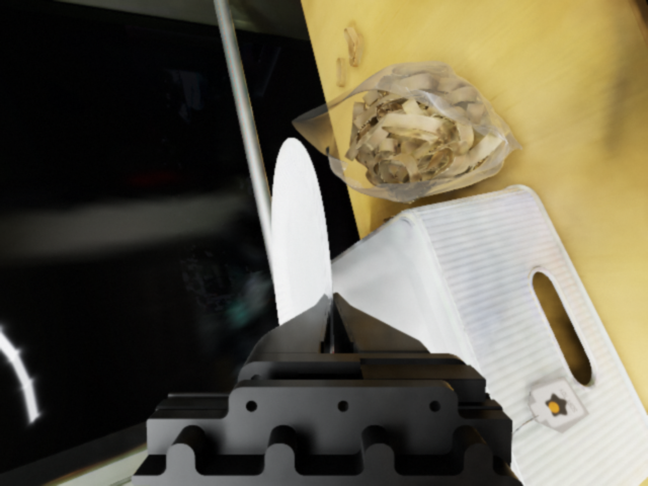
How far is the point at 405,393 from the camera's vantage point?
0.064 meters

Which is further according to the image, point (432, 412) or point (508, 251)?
point (508, 251)

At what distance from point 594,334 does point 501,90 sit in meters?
0.264

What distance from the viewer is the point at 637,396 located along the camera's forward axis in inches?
10.23

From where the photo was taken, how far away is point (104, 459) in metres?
0.456

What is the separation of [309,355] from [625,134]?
12.79 inches

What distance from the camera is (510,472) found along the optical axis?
6.1cm

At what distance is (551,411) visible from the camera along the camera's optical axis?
0.723ft

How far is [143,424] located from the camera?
56.8 centimetres

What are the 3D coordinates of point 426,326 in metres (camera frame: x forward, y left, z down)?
(0.265, -0.092, 0.075)

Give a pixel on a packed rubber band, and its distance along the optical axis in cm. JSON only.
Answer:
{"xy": [406, 124], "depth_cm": 26.2}

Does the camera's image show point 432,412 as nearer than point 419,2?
Yes

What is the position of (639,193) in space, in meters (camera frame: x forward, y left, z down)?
(0.241, -0.259, -0.040)

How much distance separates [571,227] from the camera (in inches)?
11.27

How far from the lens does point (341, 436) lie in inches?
2.54

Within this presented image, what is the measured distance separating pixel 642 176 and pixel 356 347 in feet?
0.996

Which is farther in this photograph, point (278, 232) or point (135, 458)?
point (135, 458)

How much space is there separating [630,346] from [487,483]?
1.036ft
